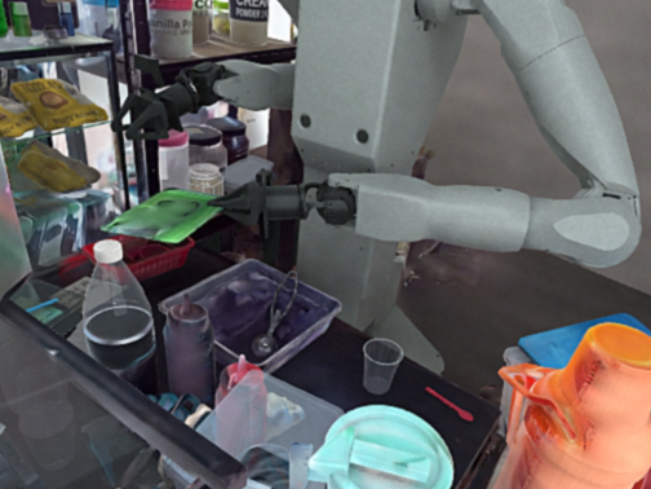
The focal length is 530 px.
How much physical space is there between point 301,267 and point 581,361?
0.753m

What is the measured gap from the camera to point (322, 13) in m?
0.902

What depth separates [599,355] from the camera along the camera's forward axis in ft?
1.688

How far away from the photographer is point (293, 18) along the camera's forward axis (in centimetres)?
115.7

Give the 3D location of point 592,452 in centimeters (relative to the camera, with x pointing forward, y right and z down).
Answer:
(51.8, 26.8, 20.9)

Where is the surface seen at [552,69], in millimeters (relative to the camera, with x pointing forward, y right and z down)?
(815, 341, -262)

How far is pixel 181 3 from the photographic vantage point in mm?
1147

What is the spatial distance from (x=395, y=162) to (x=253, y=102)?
1.113 ft

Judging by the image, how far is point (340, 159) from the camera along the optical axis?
101.0 centimetres

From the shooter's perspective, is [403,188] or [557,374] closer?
[557,374]

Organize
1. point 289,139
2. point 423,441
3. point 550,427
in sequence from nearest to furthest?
point 423,441
point 550,427
point 289,139

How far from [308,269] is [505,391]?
1.709ft

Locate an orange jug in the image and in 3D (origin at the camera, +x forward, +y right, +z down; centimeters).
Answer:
(571, 457), at (52.7, 25.2, 21.8)

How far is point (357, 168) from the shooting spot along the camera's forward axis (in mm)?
1009

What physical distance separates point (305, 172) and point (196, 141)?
1.750 ft

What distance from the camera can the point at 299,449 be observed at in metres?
0.506

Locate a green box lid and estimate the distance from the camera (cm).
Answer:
(172, 205), 89.9 cm

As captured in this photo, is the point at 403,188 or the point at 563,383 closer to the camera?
the point at 563,383

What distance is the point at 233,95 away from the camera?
109.7 cm
